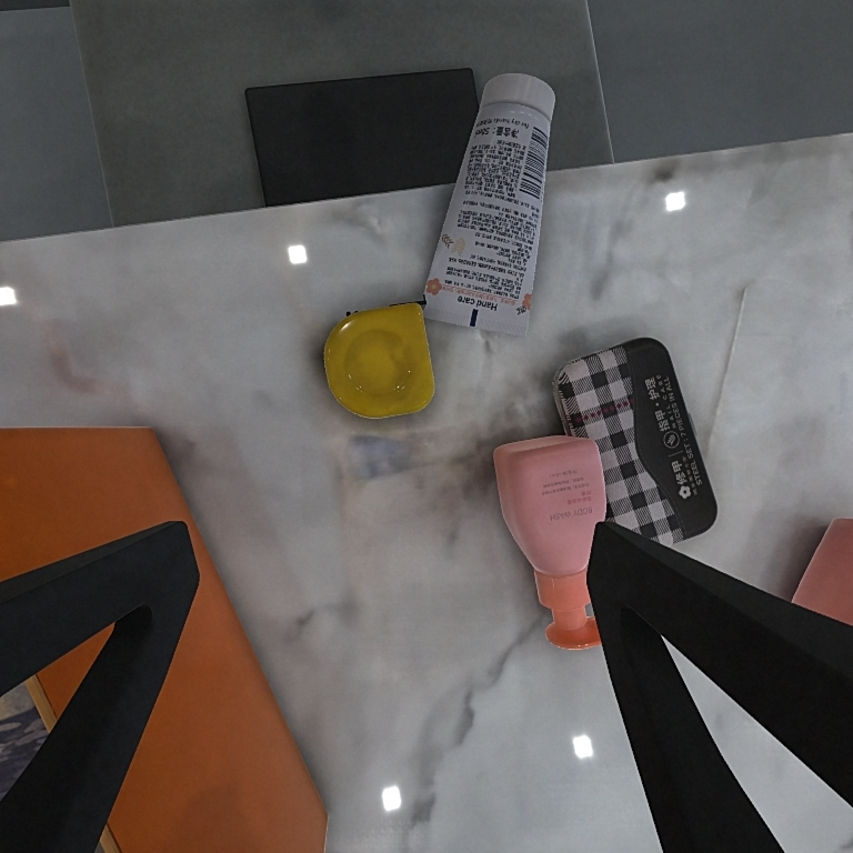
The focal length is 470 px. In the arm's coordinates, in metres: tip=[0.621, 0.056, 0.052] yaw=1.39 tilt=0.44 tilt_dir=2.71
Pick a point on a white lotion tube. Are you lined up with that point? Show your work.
White lotion tube: at (477, 293)
Spot straight below the gripper: (379, 472)
Error right in the picture ≈ 0.046 m
Error up in the picture ≈ 0.087 m
Picture right, in the arm's axes = (cos(yaw), sin(yaw)) = (cos(1.39), sin(1.39)) = (0.180, 0.984)
Picture up, in the arm's axes = (-sin(yaw), cos(yaw)) = (-0.984, 0.180)
Move = error right × picture right + error up × picture up = 0.046 × (0.180, 0.984) + 0.087 × (-0.984, 0.180) = (-0.077, 0.061) m
Goal = tip + move = (0.621, 0.056) + (-0.077, 0.061) = (0.544, 0.117) m
Length of the move = √((-0.077)² + 0.061²) = 0.098 m
Lined up (within 0.02 m)? 0.098 ≥ 0.02, so no
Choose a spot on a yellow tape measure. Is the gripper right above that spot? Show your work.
Yellow tape measure: at (379, 371)
Spot straight below the gripper: (379, 472)
Error right in the picture ≈ -0.002 m
Error up in the picture ≈ 0.047 m
Picture right, in the arm's axes = (cos(yaw), sin(yaw)) = (cos(1.39), sin(1.39)) = (0.180, 0.984)
Picture up, in the arm's axes = (-sin(yaw), cos(yaw)) = (-0.984, 0.180)
Move = error right × picture right + error up × picture up = -0.002 × (0.180, 0.984) + 0.047 × (-0.984, 0.180) = (-0.047, 0.006) m
Goal = tip + move = (0.621, 0.056) + (-0.047, 0.006) = (0.574, 0.062) m
Length of the move = √((-0.047)² + 0.006²) = 0.047 m
Lined up (within 0.02 m)? 0.047 ≥ 0.02, so no
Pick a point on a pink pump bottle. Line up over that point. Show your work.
Pink pump bottle: at (563, 512)
Spot straight below the gripper: (379, 472)
Error right in the picture ≈ 0.076 m
Error up in the picture ≈ -0.014 m
Picture right, in the arm's axes = (cos(yaw), sin(yaw)) = (cos(1.39), sin(1.39)) = (0.180, 0.984)
Picture up, in the arm's axes = (-sin(yaw), cos(yaw)) = (-0.984, 0.180)
Move = error right × picture right + error up × picture up = 0.076 × (0.180, 0.984) + (-0.014) × (-0.984, 0.180) = (0.027, 0.072) m
Goal = tip + move = (0.621, 0.056) + (0.027, 0.072) = (0.648, 0.128) m
Length of the move = √(0.027² + 0.072²) = 0.077 m
Lined up before the move (within 0.02 m)? 0.077 ≥ 0.02, so no
